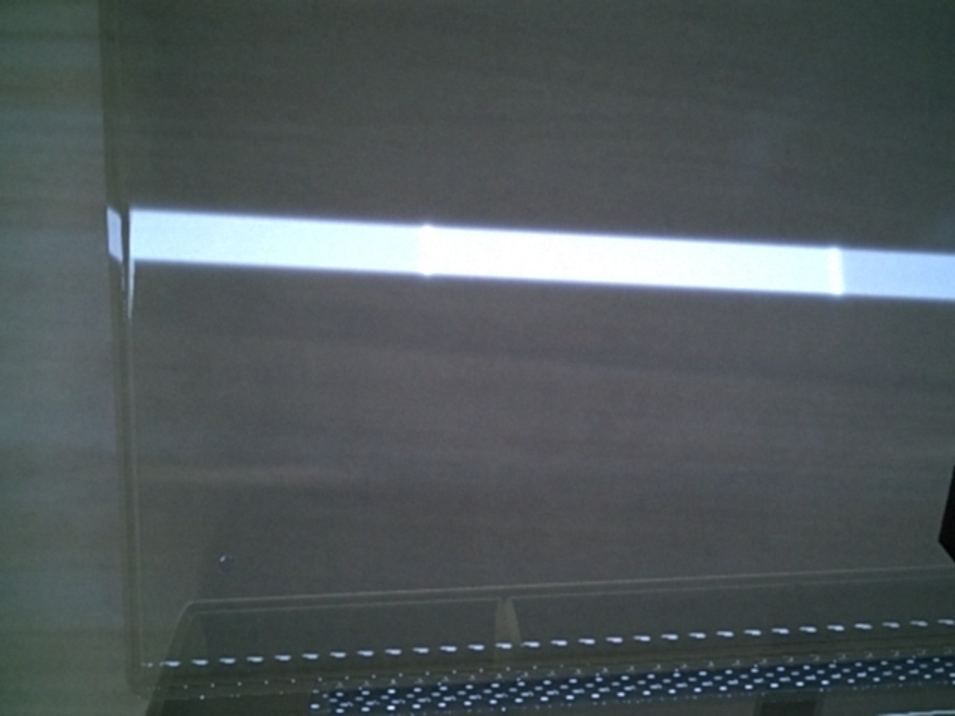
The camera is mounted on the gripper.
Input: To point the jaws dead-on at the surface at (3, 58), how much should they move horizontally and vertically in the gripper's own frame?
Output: Left: 2.9 inches; up: 1.0 inches
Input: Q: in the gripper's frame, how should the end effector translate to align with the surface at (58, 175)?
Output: Left: 2.7 inches; up: 0.3 inches
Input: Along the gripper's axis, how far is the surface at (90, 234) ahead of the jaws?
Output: Approx. 3.3 inches
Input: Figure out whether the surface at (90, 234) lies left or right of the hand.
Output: Left
